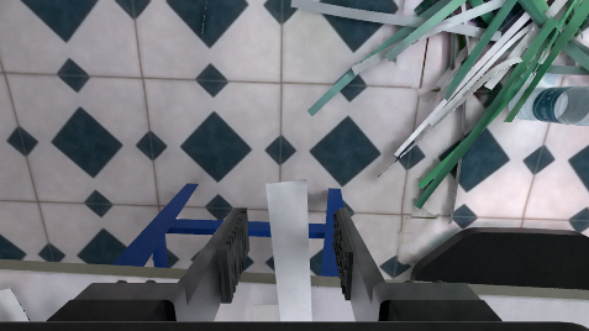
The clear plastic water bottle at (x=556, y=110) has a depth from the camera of 457 millimetres.
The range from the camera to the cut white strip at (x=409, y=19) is 520 millimetres.
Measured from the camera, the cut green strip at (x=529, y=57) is 520 millimetres away.
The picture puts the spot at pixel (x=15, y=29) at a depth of 571 millimetres.
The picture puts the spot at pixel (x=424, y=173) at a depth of 619 millimetres.
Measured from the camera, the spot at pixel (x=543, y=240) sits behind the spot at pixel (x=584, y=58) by 78 millimetres.
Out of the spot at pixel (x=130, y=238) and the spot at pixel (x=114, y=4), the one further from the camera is the spot at pixel (x=130, y=238).
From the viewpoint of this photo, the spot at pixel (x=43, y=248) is 710 millimetres away.
